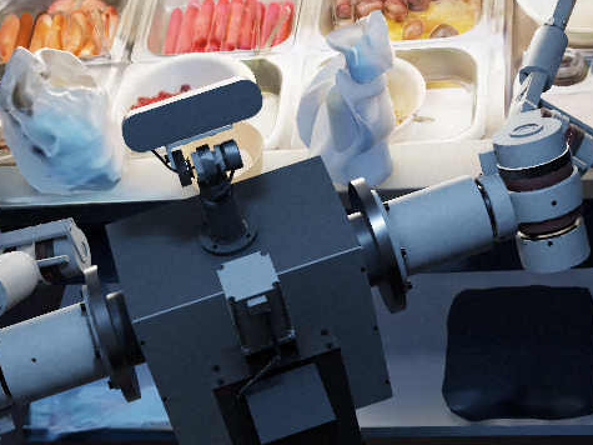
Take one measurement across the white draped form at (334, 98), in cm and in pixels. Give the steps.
Real span: about 14.8 cm
Edge pixels: (300, 98), (390, 98)
Span in pixels = 390 - 300 = 90 px
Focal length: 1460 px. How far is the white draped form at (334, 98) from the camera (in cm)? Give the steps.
Depth = focal length * real span / span in pixels = 1460 * 14.8 / 90 = 240.1 cm
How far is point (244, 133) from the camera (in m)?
2.412
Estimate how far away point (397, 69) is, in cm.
254.2
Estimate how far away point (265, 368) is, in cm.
150.3
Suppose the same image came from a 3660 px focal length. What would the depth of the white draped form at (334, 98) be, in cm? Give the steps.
Depth = focal length * real span / span in pixels = 3660 * 14.8 / 90 = 601.9 cm
